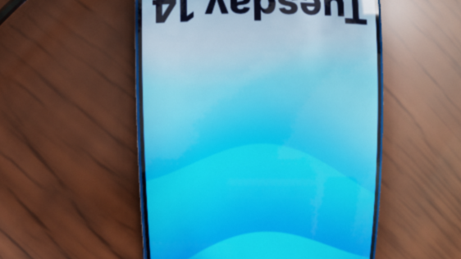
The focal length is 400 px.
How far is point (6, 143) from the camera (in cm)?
12.8
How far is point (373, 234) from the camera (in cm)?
12.3
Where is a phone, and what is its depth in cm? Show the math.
Location: (246, 257)
Edges: (139, 184), (380, 184)
Apparent span = 380 - 139 = 241 px
Real span ≈ 7.5 cm
Depth = focal length · real span / apparent span = 400 · 7.5 / 241 = 12.4 cm
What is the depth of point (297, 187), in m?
0.12
